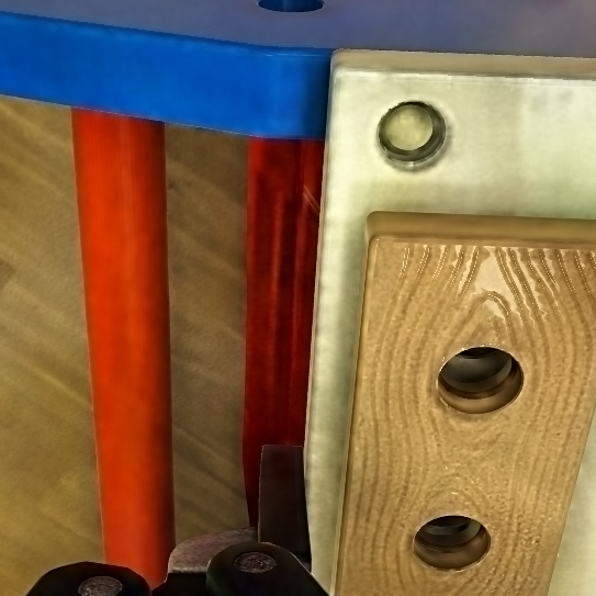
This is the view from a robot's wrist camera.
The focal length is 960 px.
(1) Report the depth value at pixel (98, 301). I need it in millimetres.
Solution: Around 223 millimetres.
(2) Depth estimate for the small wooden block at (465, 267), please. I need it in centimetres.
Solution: Estimated at 14.7 centimetres.
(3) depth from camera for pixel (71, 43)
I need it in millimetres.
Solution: Roughly 160 millimetres from the viewpoint.
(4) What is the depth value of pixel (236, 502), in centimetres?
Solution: Around 34.9 centimetres.
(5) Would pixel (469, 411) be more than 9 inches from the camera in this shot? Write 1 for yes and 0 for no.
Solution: 0
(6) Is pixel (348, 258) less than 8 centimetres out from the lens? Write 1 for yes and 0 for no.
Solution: 0
